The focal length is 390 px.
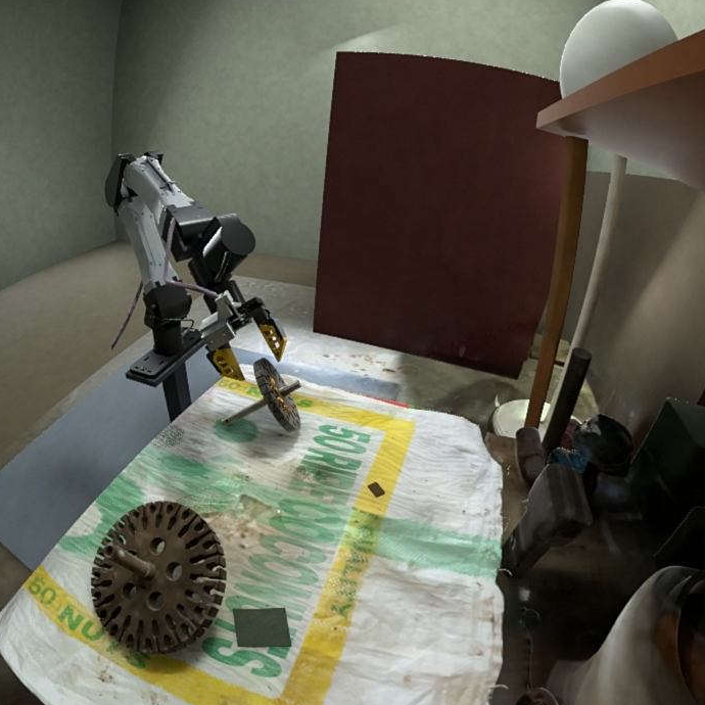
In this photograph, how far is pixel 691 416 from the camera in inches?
20.90

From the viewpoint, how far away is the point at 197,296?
5.921 feet

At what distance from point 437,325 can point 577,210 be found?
896 millimetres

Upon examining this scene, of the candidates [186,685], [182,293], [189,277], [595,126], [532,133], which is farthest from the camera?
[189,277]

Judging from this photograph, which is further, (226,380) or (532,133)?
(532,133)

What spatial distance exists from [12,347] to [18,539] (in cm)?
108.9

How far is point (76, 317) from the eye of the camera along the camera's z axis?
60.20 inches

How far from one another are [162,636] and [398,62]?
1.48m

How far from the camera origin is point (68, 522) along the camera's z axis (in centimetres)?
67.2

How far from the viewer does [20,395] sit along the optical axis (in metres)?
1.01

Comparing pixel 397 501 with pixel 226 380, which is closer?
pixel 397 501

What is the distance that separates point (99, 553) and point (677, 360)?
1.32m

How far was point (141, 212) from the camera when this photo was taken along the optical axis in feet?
2.09

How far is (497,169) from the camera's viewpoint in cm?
110.3

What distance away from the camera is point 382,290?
4.653ft

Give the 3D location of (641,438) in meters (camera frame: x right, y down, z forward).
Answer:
(0.888, 0.257, 0.936)

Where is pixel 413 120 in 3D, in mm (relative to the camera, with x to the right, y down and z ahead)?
(202, -765, 1105)

